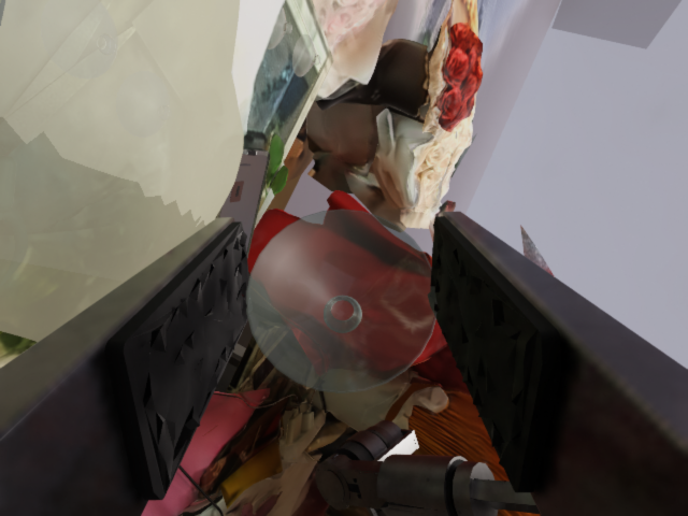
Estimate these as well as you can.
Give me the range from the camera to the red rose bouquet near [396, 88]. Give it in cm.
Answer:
91.6 cm
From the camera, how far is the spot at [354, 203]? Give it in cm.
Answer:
95.9 cm
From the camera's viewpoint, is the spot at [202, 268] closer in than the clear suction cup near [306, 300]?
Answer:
Yep
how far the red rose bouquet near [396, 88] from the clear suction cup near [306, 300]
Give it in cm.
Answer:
92.1 cm
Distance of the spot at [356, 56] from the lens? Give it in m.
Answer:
0.839 m
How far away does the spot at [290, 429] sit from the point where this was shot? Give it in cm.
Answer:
91.1 cm
